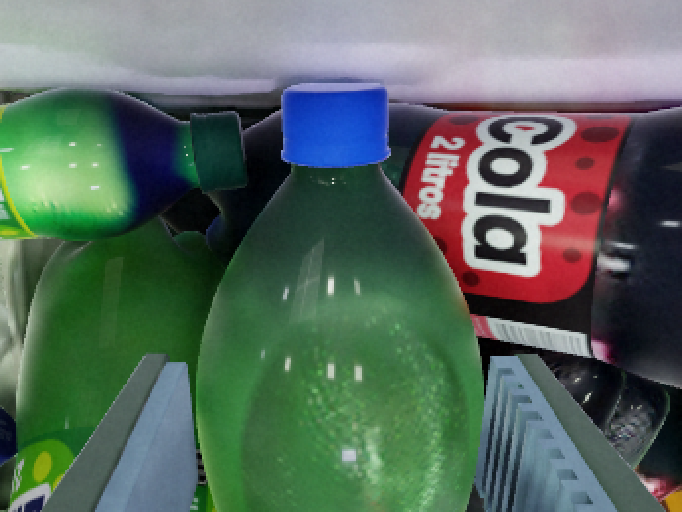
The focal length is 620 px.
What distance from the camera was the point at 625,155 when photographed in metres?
0.202

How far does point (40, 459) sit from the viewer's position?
226mm

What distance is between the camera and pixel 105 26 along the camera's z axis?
0.101 metres

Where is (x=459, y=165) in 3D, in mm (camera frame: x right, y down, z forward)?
(41, -31, 226)

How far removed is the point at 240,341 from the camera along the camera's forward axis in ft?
0.564

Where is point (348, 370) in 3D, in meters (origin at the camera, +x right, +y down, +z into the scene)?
(0.002, 0.031, 0.162)

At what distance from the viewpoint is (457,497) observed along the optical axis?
0.615 ft

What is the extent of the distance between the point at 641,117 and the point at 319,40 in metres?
0.148

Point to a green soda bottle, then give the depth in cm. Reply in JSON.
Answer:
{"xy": [295, 445], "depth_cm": 16.4}

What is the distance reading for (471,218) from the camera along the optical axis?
21.8cm

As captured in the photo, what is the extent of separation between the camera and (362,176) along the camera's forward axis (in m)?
0.175

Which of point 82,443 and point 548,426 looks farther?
point 82,443

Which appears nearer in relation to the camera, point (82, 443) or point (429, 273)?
point (429, 273)

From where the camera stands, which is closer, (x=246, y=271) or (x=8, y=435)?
(x=246, y=271)

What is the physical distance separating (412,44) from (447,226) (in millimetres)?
117

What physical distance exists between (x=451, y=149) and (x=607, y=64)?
0.336ft

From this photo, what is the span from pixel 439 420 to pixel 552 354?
0.350 ft

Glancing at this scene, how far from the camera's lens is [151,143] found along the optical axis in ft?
0.767

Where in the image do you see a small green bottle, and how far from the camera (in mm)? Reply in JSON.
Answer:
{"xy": [40, 165], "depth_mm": 221}
